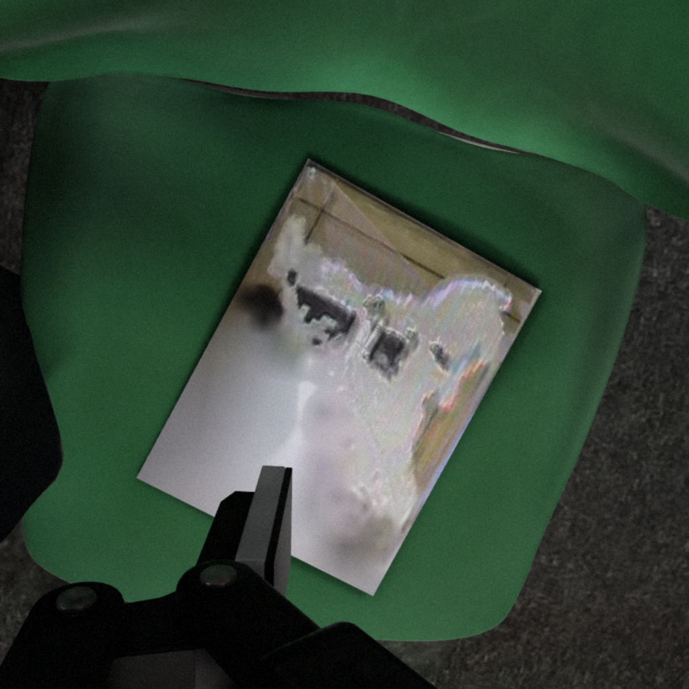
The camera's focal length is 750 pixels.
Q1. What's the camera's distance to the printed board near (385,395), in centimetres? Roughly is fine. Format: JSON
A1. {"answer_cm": 61}

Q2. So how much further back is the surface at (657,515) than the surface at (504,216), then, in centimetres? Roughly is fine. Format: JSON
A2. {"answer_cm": 53}

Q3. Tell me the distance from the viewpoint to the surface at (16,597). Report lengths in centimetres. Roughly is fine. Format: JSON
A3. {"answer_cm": 112}

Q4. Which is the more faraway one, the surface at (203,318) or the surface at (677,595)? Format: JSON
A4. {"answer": "surface at (677,595)"}

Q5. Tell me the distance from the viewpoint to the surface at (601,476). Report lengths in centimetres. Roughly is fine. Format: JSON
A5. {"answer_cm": 112}

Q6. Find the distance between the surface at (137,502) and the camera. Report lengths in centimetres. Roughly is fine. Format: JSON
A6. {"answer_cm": 61}

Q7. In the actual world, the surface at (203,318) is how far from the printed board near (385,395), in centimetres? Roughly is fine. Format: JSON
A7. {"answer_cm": 16}

